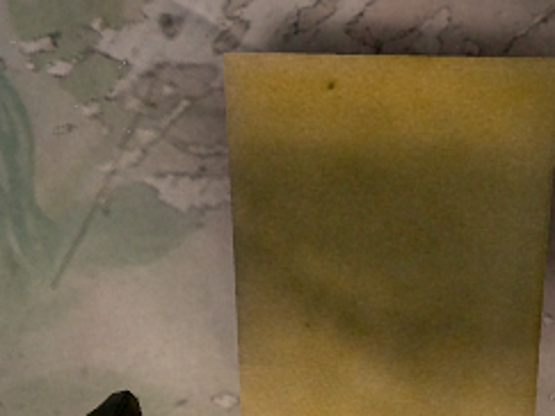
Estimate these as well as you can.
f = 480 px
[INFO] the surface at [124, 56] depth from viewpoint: 13 cm.
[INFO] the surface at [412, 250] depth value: 10 cm.
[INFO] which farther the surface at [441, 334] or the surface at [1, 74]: The surface at [1, 74].
